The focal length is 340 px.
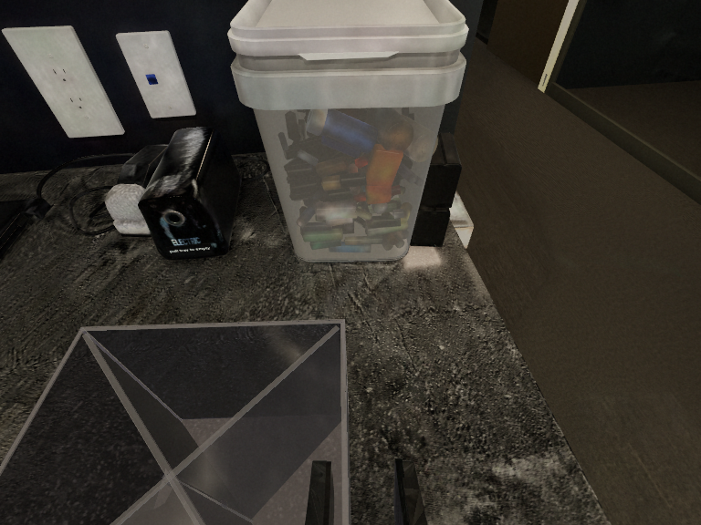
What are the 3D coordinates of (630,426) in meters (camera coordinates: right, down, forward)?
(0.901, 0.528, 1.108)

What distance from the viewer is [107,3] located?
0.445 meters

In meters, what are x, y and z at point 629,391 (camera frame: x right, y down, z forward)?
(0.960, 0.445, 1.184)

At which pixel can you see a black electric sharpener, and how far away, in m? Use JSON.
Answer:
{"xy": [192, 170], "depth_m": 0.402}

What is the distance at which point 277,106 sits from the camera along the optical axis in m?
0.273

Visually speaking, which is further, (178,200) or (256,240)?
(256,240)

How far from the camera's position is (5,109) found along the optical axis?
1.695 feet

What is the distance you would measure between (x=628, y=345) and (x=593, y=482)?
560mm

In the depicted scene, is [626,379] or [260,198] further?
[626,379]

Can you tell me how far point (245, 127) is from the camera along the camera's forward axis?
0.587 meters

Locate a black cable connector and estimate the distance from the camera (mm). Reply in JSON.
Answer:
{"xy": [34, 206], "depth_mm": 467}

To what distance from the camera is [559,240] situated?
5.573 ft

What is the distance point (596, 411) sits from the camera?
1140mm

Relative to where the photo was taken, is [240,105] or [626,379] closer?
[240,105]

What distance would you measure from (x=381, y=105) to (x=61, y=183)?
1.893ft

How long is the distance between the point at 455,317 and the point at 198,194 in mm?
314

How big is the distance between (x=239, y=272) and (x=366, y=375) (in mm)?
203

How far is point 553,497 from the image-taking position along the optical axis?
0.265 metres

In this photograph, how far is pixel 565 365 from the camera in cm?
125.3
